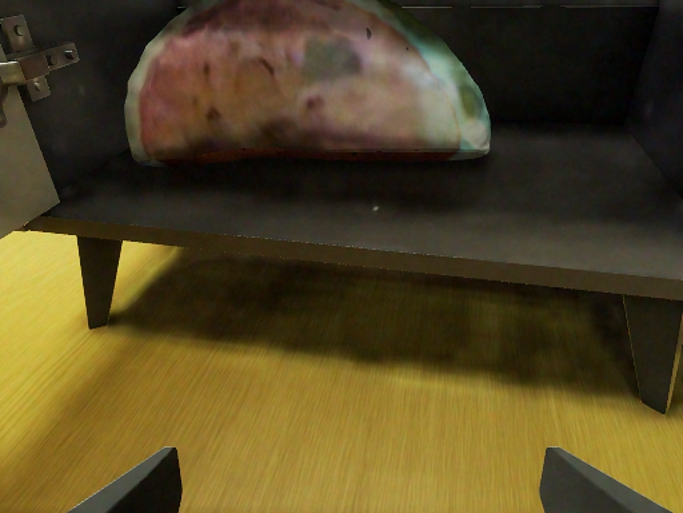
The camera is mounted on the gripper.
Ignoring left-right and up-down, how far ahead of the fingers along the approach axis is the surface at (322, 127)?
About 31.8 cm, forward only.
side-to-side offset of the surface at (160, 393) from fingertips
For the surface at (160, 393): 15.7 cm left.
I'm aiming for the surface at (276, 32): left or right from here?
Pretty sure it's left.
